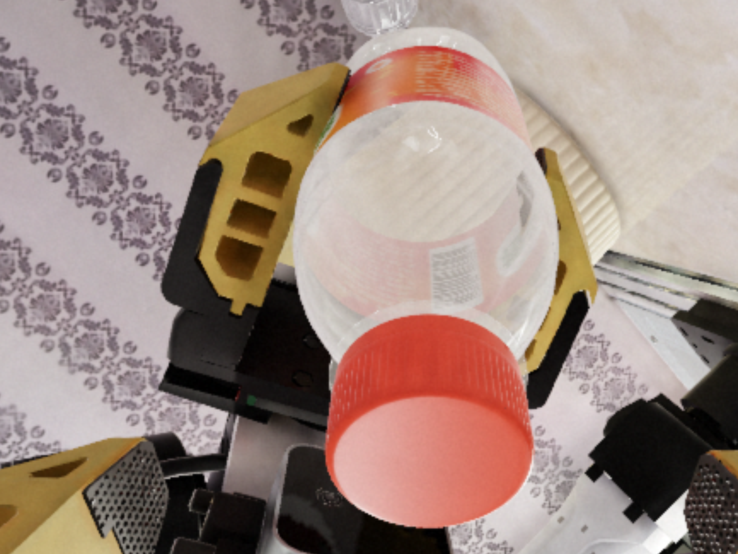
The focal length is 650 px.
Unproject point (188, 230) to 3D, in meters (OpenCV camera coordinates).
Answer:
(-0.044, -0.011, 0.165)

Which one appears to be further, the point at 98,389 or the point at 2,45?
the point at 98,389

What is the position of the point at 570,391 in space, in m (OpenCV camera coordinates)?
(0.254, 0.144, 0.806)

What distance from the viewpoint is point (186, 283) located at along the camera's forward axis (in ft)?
0.556

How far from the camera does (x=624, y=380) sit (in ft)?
2.671

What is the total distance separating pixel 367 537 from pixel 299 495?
0.060ft

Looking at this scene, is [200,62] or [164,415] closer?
[200,62]

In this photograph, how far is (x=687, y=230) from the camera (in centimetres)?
46.5

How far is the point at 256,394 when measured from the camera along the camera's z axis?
0.187 metres

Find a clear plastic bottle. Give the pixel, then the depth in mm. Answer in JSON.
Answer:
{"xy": [447, 224], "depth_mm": 107}

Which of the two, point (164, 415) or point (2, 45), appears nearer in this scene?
point (2, 45)

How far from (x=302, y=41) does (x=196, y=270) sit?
0.586 metres

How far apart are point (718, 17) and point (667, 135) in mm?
117

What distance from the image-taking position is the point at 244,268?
17.3 cm

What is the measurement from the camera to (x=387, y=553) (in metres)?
0.139

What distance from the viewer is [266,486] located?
18.3cm

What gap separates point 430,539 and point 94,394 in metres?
0.663

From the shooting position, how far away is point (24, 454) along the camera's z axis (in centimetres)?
73.1
